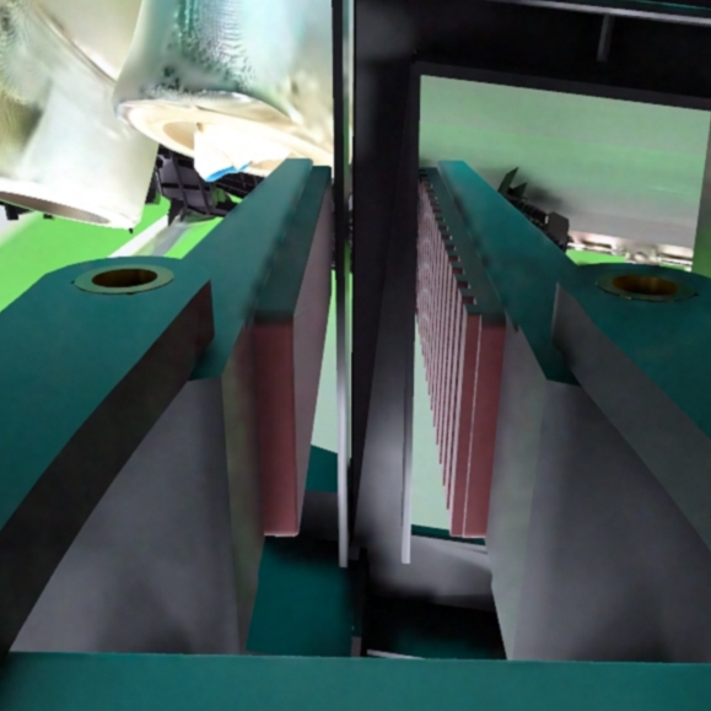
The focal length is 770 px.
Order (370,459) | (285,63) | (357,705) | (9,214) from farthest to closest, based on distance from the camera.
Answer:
(9,214)
(285,63)
(370,459)
(357,705)

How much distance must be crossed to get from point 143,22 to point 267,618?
1.068 ft

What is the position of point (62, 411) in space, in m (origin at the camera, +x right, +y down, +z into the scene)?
(-0.012, 0.002, 0.032)

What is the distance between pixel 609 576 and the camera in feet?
0.17

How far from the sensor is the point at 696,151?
653 mm

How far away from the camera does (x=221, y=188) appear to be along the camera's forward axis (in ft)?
3.14

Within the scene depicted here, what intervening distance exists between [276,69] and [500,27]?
10.18 inches

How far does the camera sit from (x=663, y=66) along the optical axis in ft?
0.37

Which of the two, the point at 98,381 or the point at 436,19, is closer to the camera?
the point at 98,381

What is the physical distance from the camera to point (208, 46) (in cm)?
34.7

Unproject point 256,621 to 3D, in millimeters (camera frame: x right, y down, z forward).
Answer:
(-17, 45, 130)

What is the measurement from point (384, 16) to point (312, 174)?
0.079ft

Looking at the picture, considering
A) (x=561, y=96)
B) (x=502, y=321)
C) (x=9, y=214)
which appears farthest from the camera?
(x=9, y=214)

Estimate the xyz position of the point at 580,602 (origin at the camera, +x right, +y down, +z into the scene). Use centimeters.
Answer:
(1.5, 1.7, 5.2)

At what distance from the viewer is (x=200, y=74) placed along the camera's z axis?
0.34 m

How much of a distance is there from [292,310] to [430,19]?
0.225 ft

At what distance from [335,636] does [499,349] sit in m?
0.08

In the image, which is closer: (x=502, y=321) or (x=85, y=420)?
(x=85, y=420)

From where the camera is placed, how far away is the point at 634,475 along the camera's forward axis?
0.05 m

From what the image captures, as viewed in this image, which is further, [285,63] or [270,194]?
[285,63]

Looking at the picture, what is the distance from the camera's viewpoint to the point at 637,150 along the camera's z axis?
680 mm

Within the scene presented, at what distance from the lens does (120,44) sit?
0.46 metres

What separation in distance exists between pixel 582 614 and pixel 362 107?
0.267 ft
